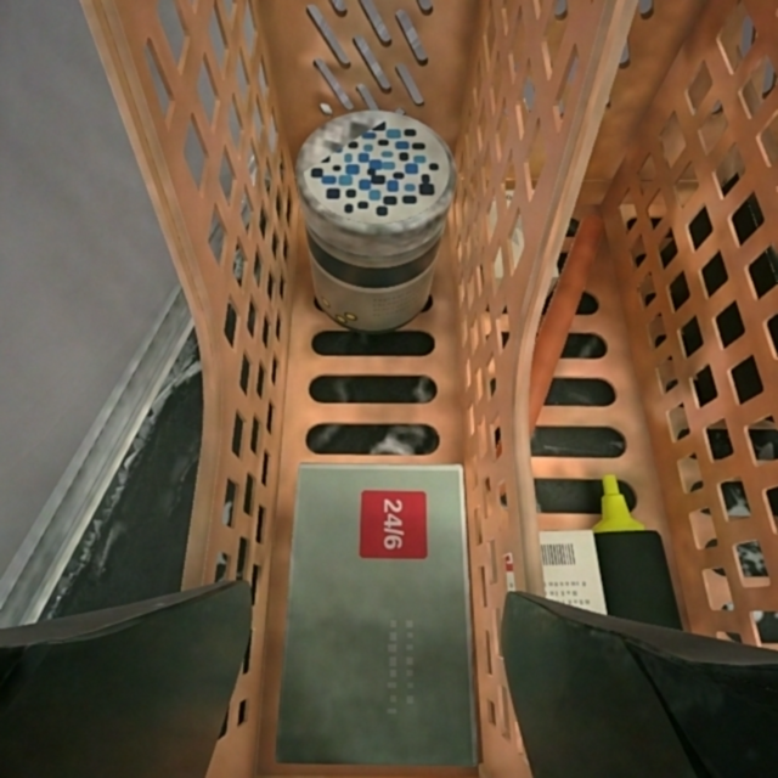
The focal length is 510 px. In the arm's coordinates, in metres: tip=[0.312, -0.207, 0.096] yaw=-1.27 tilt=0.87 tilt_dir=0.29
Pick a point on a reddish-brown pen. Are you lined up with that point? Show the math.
Reddish-brown pen: pixel (551, 333)
Spot straight below the gripper: (382, 591)
Offset right in the image ≈ 0.076 m
Offset up in the image ≈ 0.107 m
Image right, in the arm's axes = (cos(yaw), sin(yaw)) = (cos(-1.27), sin(-1.27)) = (0.296, -0.955)
Image up, in the arm's axes = (-sin(yaw), cos(yaw)) = (0.955, 0.296)
Move = offset right · image right + offset up · image up = 0.076 · (0.296, -0.955) + 0.107 · (0.955, 0.296) = (0.125, -0.041) m
Goal = tip + move = (0.312, -0.207) + (0.125, -0.041) = (0.437, -0.248) m
Distance to move = √(0.125² + (-0.041)²) = 0.132 m
Lined up (within 0.02 m)? 0.132 ≥ 0.02, so no
